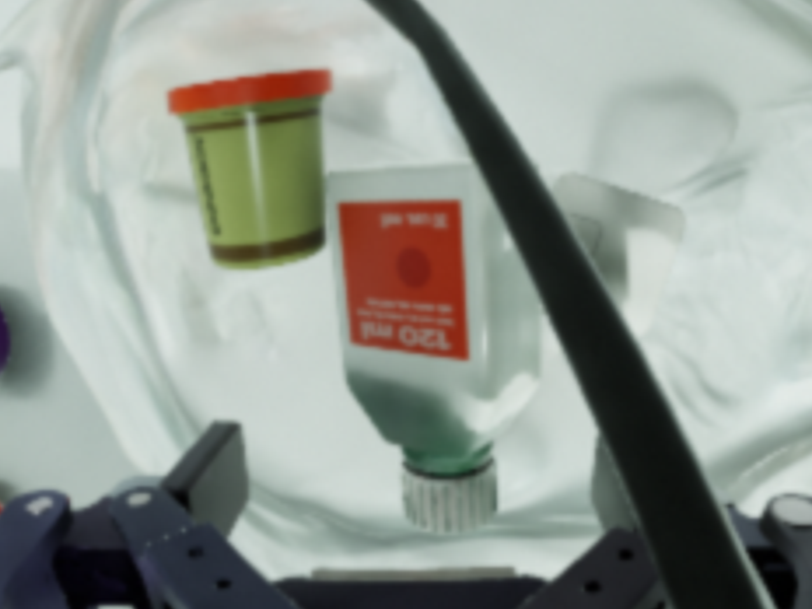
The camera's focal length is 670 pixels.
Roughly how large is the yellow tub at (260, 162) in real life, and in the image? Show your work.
Real span ≈ 3.8 cm
Edges: (196, 193), (325, 176)
Span in the image = √((325 - 196)² + (193 - 176)²) = 130 px
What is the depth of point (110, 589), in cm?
10.8
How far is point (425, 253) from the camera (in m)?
0.176
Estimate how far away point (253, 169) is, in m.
0.175
